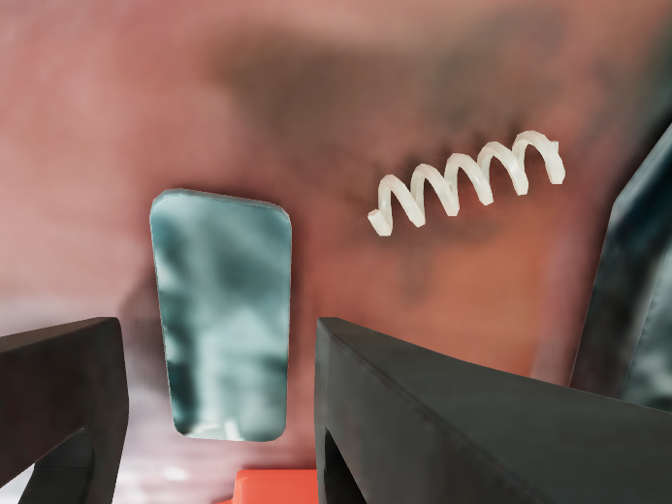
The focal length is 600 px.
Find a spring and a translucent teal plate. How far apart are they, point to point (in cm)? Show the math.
Spring: at (556, 170), depth ≈ 6.2 cm
Translucent teal plate: at (240, 325), depth ≈ 7.5 cm
Gap across the image ≈ 3.7 cm
Depth gap = 7.5 - 6.2 = 1.3 cm
Straight-line distance = sqrt(gap across the image^2 + depth gap^2) = sqrt(3.7^2 + 1.3^2) = 3.9 cm
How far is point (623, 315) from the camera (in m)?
0.07
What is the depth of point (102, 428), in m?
0.07
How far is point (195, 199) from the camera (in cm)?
6.5
